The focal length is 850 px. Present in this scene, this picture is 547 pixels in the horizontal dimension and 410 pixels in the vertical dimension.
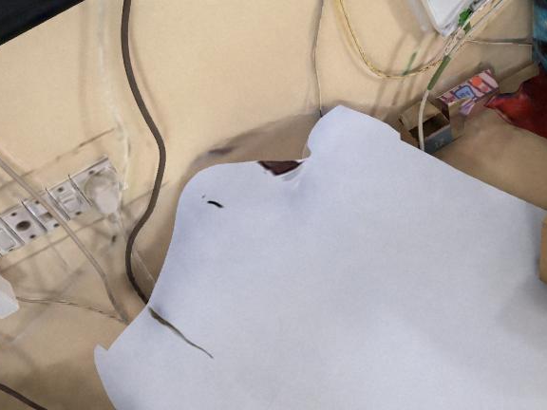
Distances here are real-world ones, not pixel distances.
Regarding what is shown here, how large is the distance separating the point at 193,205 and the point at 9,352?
1.050ft

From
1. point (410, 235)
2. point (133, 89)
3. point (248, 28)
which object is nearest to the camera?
point (133, 89)

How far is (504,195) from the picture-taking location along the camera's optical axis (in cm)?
98.9

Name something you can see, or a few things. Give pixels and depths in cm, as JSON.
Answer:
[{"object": "white cable", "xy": [457, 45], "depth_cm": 94.6}, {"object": "dark cable", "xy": [123, 18], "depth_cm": 74.0}]

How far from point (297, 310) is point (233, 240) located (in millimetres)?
109

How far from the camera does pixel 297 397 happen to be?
895 millimetres

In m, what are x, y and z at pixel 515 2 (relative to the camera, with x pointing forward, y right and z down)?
(1.029, 0.295, -0.248)

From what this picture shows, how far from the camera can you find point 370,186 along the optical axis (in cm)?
100.1

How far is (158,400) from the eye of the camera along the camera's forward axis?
0.923 meters

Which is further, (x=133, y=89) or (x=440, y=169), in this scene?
(x=440, y=169)

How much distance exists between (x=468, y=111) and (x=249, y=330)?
380 millimetres

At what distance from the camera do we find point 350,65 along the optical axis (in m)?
0.970

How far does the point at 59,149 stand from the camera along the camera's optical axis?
2.806ft

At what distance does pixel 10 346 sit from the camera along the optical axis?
41.51 inches

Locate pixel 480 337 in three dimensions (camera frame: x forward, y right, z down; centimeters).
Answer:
(90.8, 22.2, 14.3)

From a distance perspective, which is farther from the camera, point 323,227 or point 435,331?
point 323,227

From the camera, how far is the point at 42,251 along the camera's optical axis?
953 millimetres

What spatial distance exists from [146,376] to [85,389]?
12.46 inches
